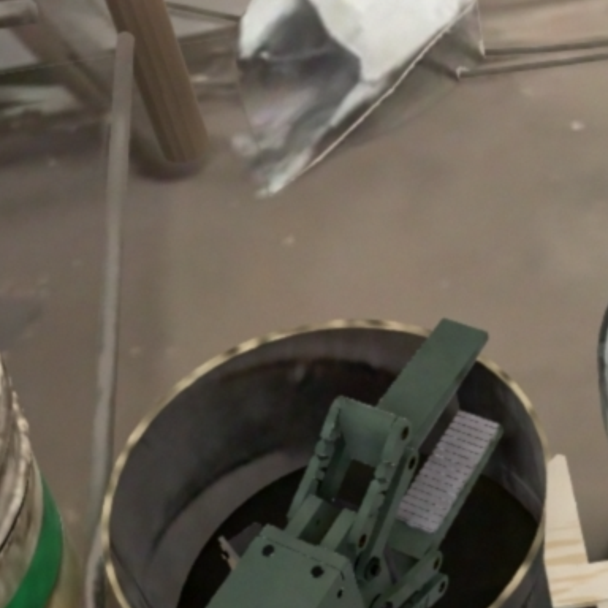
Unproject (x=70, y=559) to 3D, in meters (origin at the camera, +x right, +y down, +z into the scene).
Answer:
(-0.179, 0.196, 1.068)

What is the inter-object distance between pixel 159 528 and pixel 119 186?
1.187ft

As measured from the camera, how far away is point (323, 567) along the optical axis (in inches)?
20.90

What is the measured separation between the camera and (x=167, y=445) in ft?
3.316

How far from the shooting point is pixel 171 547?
104.0 centimetres

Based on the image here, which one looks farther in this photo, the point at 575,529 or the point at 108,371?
the point at 108,371

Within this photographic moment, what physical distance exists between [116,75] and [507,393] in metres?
0.607

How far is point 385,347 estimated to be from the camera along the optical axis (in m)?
1.018

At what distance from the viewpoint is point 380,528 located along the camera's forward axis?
0.558 metres

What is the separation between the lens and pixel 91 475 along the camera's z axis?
40.18 inches

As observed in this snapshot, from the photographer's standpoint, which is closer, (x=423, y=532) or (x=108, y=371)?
(x=423, y=532)

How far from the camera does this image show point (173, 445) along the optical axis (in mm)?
1017

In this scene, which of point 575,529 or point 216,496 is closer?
point 575,529

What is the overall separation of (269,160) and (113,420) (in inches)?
22.58

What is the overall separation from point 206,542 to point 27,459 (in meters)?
0.182

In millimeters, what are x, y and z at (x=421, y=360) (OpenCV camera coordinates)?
(52, 25, 603)

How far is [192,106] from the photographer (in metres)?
1.565

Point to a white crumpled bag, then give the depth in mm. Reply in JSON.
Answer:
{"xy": [314, 13], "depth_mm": 1525}
